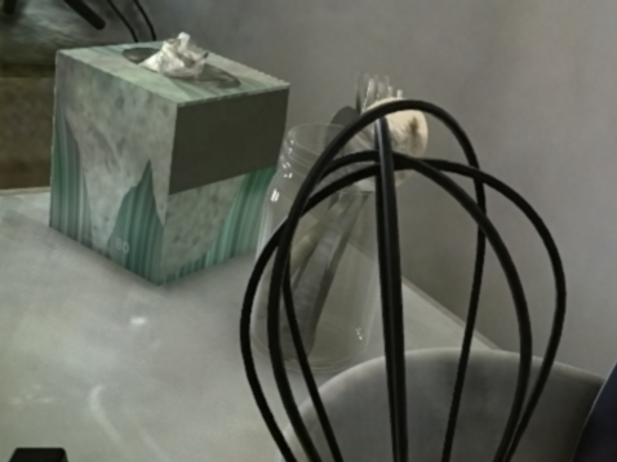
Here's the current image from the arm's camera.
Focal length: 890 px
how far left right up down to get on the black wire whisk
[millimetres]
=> Right by 21 millimetres, then down by 26 millimetres
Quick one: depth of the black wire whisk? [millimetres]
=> 170 millimetres
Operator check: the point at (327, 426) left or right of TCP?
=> Left
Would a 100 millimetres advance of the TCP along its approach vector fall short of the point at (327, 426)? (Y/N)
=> N
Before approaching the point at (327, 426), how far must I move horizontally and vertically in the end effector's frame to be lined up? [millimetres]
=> Left by 15 millimetres, then down by 39 millimetres
